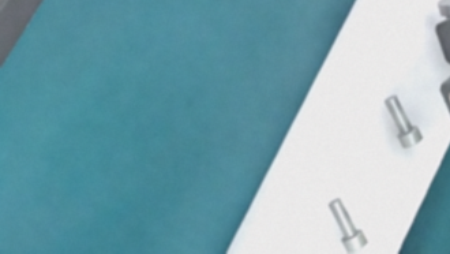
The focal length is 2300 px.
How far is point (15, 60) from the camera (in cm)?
59.9
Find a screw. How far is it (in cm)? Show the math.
Location: (412, 134)
Endpoints: (390, 96), (414, 145)
Span in pixels = √((414 − 390)² + (145 − 96)²) = 55 px
Actual span ≈ 1.6 cm
Depth = focal length × actual span ÷ span in pixels = 2300 × 1.6 ÷ 55 = 66.9 cm
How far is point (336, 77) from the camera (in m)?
0.664
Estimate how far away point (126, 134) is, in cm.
62.3
